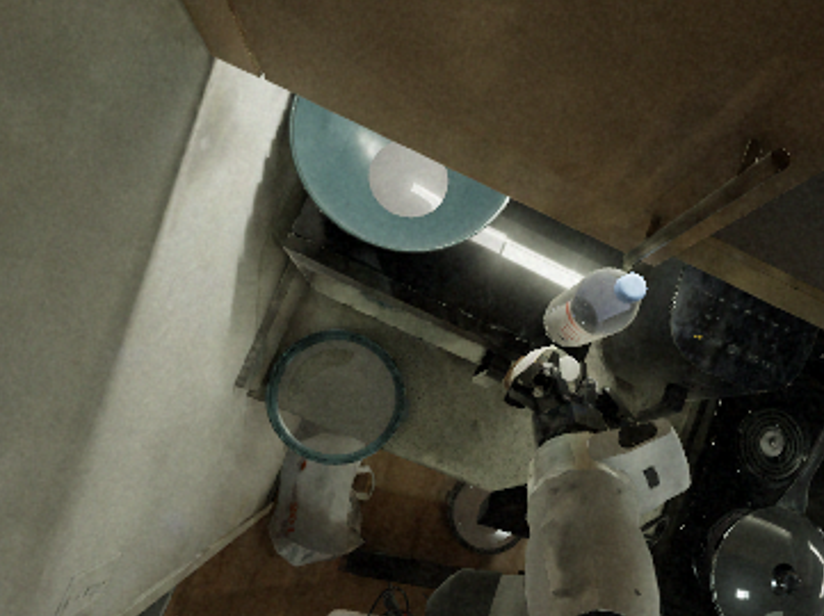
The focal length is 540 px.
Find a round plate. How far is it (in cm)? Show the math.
Location: (366, 414)
Edge pixels: (287, 349), (383, 444)
Size in the image = sqrt((383 - 287)**2 + (444 - 349)**2) = 135 px
Physical size ~ 25.7 cm
Depth = focal length * physical size / size in the image = 540 * 25.7 / 135 = 102.8 cm
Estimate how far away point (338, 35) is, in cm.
38.5
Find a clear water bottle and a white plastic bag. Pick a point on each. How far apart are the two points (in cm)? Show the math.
Clear water bottle: at (592, 320), depth ~ 65.7 cm
White plastic bag: at (329, 505), depth ~ 157.0 cm
Offset in the image plane ~ 72.9 cm
Depth offset = 157.0 - 65.7 = 91.3 cm
Distance = sqrt(offset in the image plane**2 + depth offset**2) = sqrt(72.9**2 + 91.3**2) = 116.8 cm
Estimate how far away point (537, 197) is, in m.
0.501
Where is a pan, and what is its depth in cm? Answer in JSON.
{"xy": [804, 473], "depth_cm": 106.3}
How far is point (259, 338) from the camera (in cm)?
94.1
